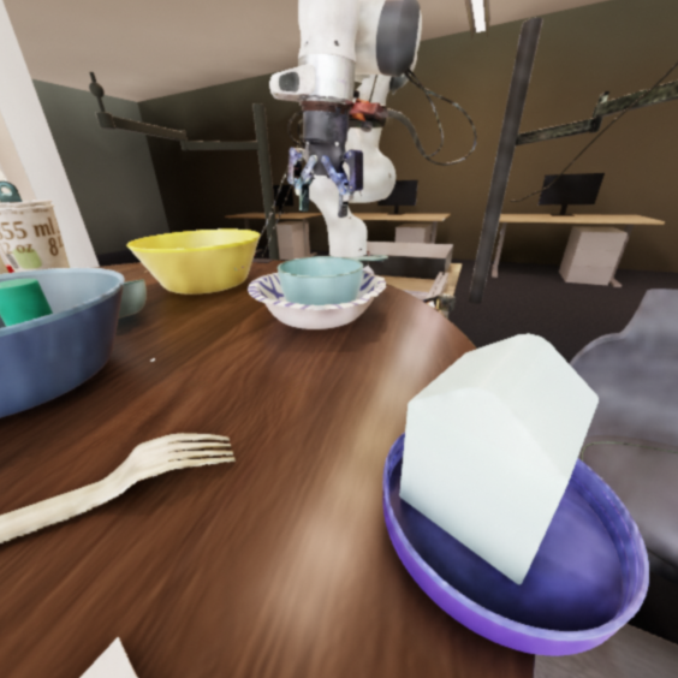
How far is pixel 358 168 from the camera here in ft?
1.65

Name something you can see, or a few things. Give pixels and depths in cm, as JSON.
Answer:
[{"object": "yellow bowl", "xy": [219, 249], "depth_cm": 37.4}, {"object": "white patterned dish", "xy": [320, 317], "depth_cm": 28.7}]

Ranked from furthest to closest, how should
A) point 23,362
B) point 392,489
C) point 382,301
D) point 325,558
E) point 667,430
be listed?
point 667,430, point 382,301, point 23,362, point 392,489, point 325,558

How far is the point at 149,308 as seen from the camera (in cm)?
37.3

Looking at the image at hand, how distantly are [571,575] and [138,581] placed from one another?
161mm

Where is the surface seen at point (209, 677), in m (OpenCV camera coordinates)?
(-0.040, 0.102, 0.092)

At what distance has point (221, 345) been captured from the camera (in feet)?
0.93

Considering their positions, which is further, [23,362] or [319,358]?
[319,358]

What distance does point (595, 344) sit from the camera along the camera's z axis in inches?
39.23

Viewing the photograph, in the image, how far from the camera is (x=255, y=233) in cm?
47.1

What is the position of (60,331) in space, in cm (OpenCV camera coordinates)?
(-17.2, -0.5, 18.4)

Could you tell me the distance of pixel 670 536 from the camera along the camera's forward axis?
691 mm

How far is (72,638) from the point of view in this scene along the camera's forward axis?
0.325ft

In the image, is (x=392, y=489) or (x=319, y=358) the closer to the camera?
(x=392, y=489)

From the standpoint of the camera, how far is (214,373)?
0.792ft

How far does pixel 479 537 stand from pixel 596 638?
3.6 centimetres

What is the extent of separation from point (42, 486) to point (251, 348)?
160 millimetres
